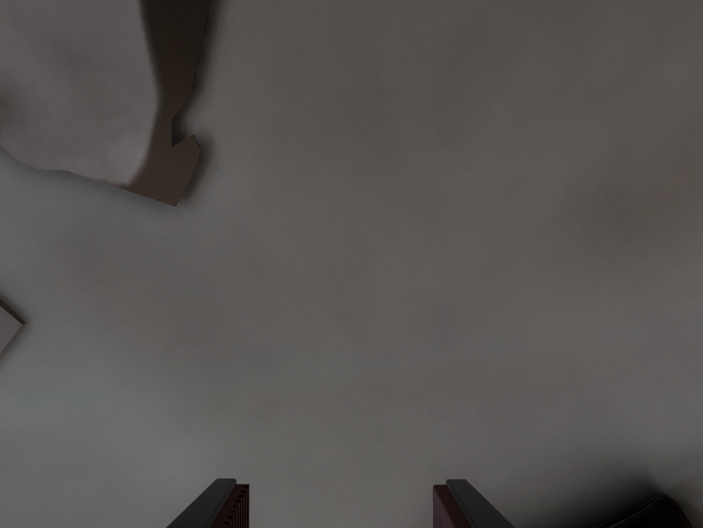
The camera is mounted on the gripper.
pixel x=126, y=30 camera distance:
222 mm
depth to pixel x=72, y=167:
230 mm
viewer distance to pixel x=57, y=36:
223 mm
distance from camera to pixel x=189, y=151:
228 mm
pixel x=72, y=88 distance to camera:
226 mm
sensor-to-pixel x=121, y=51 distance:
223 mm
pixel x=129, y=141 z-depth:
228 mm
